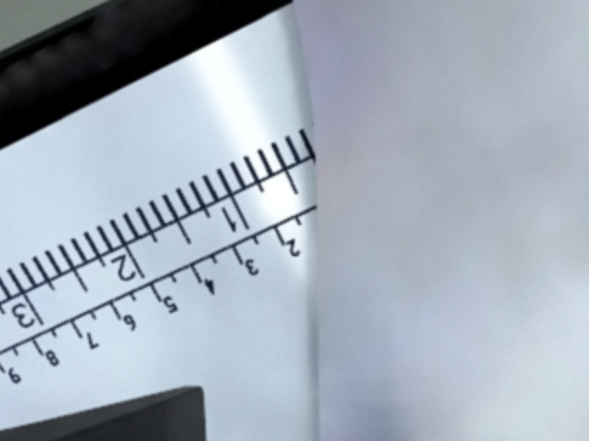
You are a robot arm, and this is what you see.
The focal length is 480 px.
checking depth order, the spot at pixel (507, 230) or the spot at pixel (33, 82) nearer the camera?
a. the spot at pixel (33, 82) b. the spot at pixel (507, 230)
b
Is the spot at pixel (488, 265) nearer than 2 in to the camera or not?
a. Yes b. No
b
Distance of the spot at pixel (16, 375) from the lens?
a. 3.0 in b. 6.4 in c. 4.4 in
c
